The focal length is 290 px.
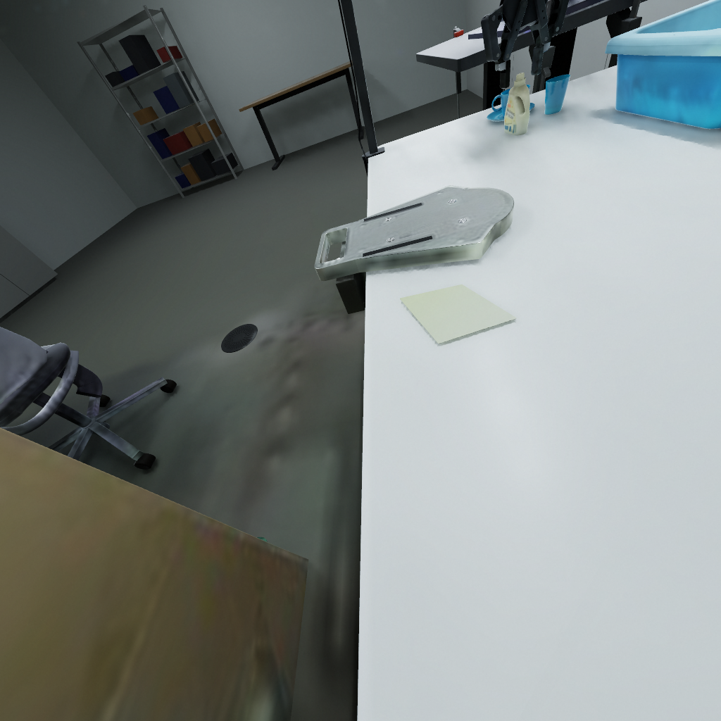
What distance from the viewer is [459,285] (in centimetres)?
32.7

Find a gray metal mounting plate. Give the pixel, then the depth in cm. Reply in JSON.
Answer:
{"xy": [400, 229], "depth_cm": 41.4}

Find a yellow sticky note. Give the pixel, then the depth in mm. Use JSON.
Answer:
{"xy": [464, 317], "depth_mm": 292}

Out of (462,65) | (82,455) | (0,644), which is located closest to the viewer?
(0,644)

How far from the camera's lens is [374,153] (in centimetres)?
78.7

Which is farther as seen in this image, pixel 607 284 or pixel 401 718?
pixel 607 284

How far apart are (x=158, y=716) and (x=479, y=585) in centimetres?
49.5

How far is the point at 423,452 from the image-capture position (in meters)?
0.217

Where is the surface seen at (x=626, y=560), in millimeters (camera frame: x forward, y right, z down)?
(150, 138, 103)

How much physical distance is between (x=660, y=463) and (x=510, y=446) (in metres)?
0.080

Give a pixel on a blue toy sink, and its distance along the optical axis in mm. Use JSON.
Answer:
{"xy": [676, 34], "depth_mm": 395}

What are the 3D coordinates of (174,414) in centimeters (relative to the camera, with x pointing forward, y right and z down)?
(132.5, -85.1, 24.6)

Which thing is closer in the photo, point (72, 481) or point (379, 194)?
point (72, 481)

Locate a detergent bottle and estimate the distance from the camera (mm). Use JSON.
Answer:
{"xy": [517, 108], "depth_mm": 557}

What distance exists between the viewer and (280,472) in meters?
0.981

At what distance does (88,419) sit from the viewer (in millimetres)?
1237

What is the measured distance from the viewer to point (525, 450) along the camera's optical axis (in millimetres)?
198

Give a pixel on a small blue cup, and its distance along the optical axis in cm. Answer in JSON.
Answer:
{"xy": [552, 87], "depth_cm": 58.0}

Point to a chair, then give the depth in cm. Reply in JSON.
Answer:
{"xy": [31, 367], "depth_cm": 100.7}

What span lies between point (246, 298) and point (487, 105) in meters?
1.626

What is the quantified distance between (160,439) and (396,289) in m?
1.334

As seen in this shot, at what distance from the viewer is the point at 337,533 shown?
807 millimetres

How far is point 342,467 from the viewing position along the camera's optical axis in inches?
36.61
